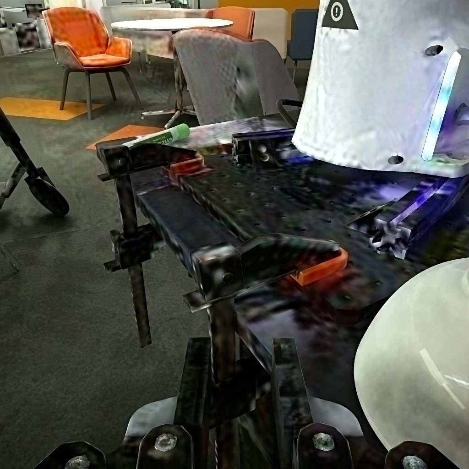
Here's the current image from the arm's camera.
The vertical component of point [388, 137]'s offset from the gripper axis, in the wrist image, is 44 millimetres up.
The vertical component of point [385, 89]'s offset from the gripper axis, in the wrist image, is 78 millimetres up.
Relative to the end effector, point [461, 225] falls on the right.
The horizontal offset in the image from the tool tip to point [385, 89] is 108 millimetres to the right.
The left/right displacement of point [388, 137] relative to the tool tip is 114 millimetres to the right.
